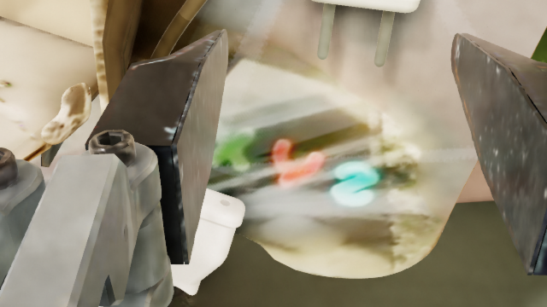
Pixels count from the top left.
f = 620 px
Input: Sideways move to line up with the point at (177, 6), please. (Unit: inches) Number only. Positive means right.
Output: -2.0
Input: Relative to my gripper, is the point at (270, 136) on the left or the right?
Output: left
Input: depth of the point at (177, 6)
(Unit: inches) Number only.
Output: 8.6
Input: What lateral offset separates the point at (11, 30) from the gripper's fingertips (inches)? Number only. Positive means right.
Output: -4.3
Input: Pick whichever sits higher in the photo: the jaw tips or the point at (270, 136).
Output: the jaw tips
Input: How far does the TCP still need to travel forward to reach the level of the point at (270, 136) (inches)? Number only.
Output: 3.1
